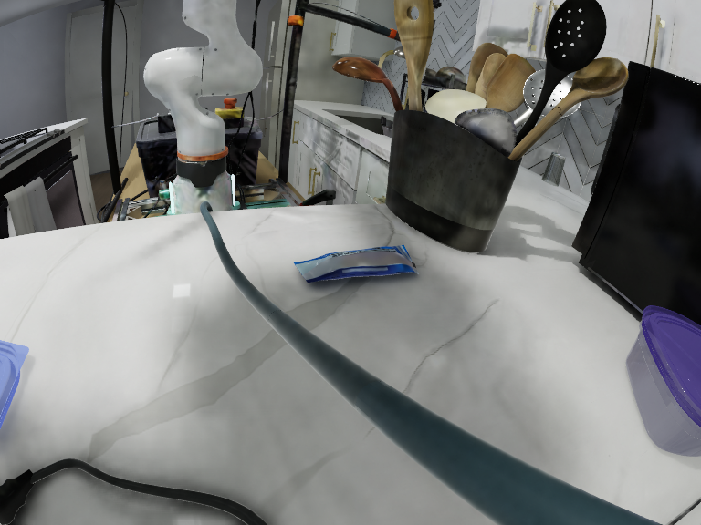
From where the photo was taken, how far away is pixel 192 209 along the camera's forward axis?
0.643 m

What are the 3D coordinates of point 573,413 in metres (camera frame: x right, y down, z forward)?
(0.180, 0.122, 0.192)

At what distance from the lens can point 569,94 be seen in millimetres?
272

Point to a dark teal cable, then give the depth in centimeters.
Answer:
(490, 492), 2.7 centimeters

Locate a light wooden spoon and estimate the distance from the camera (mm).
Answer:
(592, 84), 258 mm

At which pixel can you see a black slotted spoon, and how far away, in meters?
(557, 72), 0.264 meters

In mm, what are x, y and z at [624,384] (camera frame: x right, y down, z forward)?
(272, 121, 215)

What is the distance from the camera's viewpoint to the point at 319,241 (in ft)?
1.201

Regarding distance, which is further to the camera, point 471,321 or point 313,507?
point 471,321

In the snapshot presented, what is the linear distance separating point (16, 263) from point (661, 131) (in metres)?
0.818

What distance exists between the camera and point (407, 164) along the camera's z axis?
1.318 ft

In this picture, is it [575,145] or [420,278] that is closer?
[420,278]

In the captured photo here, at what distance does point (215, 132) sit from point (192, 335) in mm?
517

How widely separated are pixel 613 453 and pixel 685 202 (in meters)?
0.307

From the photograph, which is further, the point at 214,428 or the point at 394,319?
the point at 394,319

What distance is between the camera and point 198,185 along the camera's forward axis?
0.620 meters

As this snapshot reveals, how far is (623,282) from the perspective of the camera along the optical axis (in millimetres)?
323

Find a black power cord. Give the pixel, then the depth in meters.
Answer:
[244, 516], 0.116 meters

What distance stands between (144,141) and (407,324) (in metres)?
0.783

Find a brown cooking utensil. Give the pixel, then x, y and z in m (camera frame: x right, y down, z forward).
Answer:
[360,71], at (0.014, -0.274, 0.398)

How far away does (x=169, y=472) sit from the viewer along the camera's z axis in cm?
13.0

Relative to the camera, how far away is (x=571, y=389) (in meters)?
0.213
